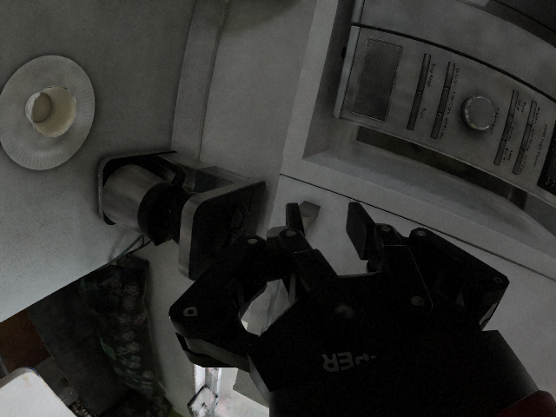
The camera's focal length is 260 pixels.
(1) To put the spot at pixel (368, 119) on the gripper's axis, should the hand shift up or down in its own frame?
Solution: Up
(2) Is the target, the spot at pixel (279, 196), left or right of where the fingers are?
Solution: Left
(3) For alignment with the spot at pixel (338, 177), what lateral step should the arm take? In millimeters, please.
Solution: Right by 26 mm
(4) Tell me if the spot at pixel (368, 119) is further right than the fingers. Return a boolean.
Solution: True
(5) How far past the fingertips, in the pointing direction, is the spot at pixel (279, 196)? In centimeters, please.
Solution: About 7.8 cm
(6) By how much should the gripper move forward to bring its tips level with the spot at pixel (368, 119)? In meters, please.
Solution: About 0.061 m
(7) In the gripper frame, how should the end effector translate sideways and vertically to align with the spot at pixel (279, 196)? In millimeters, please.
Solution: Left by 22 mm, then down by 17 mm
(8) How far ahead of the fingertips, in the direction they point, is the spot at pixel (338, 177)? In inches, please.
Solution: About 2.2 in
